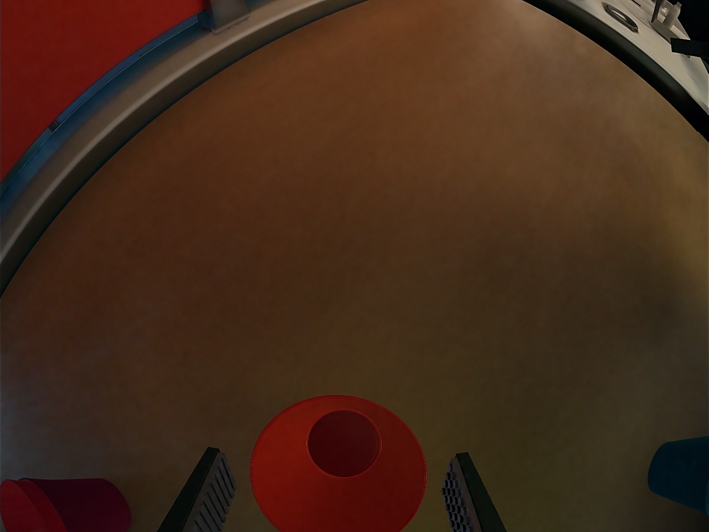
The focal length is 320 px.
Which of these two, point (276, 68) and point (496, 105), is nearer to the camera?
point (496, 105)

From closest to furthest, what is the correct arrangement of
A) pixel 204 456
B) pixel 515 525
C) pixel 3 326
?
pixel 204 456 < pixel 515 525 < pixel 3 326

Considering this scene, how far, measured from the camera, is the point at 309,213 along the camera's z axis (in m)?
0.252

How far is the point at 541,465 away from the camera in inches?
7.02

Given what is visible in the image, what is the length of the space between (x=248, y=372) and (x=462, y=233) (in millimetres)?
196

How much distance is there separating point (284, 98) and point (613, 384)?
42.9 centimetres

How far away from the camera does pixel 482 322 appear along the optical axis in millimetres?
220

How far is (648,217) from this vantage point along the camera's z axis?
0.845 feet

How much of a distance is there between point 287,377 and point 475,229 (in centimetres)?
18.6

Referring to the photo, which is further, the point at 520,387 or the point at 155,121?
the point at 155,121

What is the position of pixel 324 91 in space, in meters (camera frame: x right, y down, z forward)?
(-0.033, -0.190, 0.308)

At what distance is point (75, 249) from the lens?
243 mm

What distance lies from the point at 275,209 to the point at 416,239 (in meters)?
0.118

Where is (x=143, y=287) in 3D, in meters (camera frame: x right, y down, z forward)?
(-0.181, 0.019, 0.229)

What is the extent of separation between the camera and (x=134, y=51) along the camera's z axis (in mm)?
252

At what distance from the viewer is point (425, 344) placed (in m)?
0.215

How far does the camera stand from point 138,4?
0.210 metres
